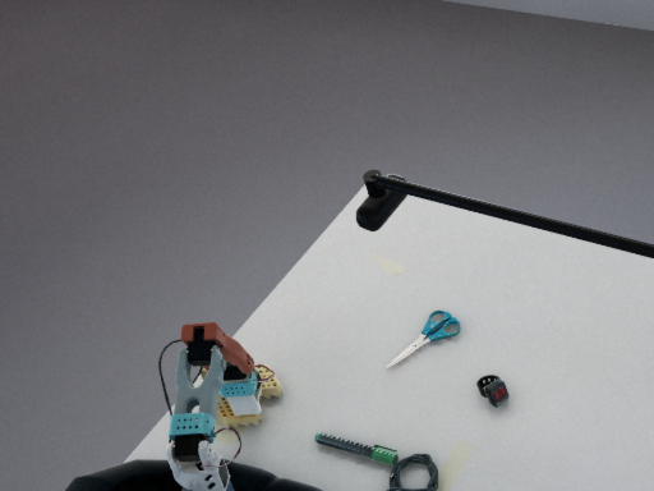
Q: Distance of the point at column 319, row 420 from camera < 410 centimetres?
A: yes
Q: What distance separates the point at column 271, row 168 from the camera in cm? Leave out the unit.
A: 344
Q: Which is nearest the camera out of the black bike light at column 500, row 389 and the point at column 492, row 244?
A: black bike light at column 500, row 389
